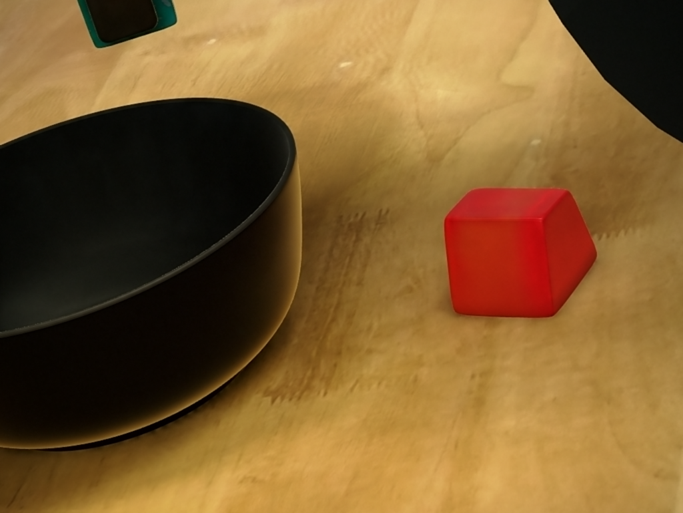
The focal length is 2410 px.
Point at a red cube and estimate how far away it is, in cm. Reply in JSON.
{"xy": [501, 240], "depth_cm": 82.7}
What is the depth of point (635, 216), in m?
0.873
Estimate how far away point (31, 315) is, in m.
0.922
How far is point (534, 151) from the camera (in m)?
0.945
